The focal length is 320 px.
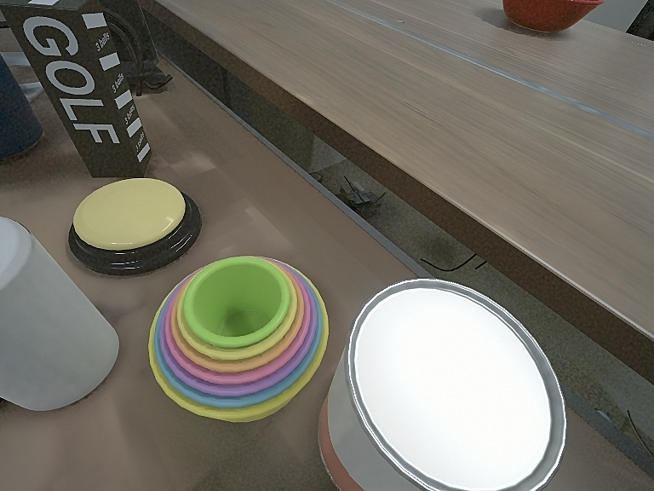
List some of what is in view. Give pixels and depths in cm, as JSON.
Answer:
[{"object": "multicoloured stacking cups", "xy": [249, 291], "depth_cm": 16.3}]

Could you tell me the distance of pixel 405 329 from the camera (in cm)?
10.5

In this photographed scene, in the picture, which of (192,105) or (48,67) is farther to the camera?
(192,105)

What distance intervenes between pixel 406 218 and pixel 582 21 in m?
0.93

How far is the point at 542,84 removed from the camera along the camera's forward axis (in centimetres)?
38.3

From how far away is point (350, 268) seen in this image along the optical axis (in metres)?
0.24

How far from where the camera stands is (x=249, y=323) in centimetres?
17.0

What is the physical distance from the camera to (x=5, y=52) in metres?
0.39

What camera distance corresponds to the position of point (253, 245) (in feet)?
0.79

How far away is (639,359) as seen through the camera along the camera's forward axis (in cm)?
17.2

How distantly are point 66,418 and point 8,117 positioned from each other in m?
0.25

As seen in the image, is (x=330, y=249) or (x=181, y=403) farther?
(x=330, y=249)

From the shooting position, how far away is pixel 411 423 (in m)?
0.09

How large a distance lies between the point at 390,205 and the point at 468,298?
57.80 inches

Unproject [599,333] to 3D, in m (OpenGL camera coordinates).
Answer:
(0.155, -0.050, -0.182)

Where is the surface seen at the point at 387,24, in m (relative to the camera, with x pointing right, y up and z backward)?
(0.090, 0.330, -0.477)

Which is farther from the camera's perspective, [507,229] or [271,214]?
[271,214]

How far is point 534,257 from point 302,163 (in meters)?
1.44
